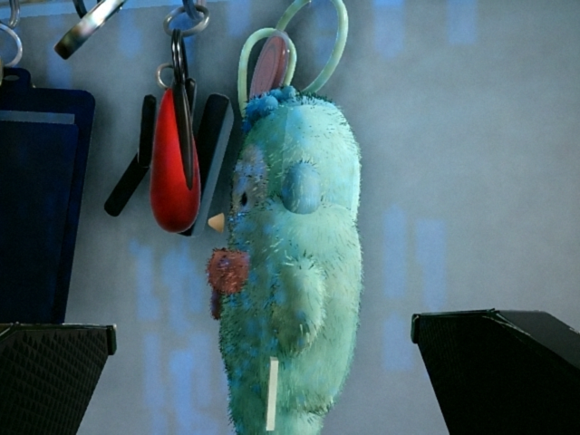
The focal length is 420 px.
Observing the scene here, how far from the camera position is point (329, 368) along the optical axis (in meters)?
0.10

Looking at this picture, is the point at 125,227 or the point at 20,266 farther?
the point at 125,227

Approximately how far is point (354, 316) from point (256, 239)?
3.1 cm

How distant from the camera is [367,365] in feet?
0.57

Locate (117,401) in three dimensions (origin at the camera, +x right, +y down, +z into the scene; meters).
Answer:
(-0.082, 0.087, 0.198)

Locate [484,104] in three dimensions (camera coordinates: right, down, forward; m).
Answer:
(0.072, -0.042, 0.158)

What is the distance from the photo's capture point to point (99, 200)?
7.54 inches

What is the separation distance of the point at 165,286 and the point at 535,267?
15.0 centimetres

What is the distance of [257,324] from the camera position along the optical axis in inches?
3.95

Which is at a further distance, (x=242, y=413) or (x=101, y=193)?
(x=101, y=193)

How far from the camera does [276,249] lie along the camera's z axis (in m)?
0.10

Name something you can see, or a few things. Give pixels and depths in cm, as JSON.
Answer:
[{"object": "teal plush keychain", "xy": [294, 222], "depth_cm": 10.4}]

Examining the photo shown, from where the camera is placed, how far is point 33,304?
16.0cm

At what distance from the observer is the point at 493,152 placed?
159 mm

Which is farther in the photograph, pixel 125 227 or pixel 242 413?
pixel 125 227

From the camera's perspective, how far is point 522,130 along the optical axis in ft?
0.51

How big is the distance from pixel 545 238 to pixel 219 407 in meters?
0.15

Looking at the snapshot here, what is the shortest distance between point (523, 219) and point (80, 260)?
19.0cm
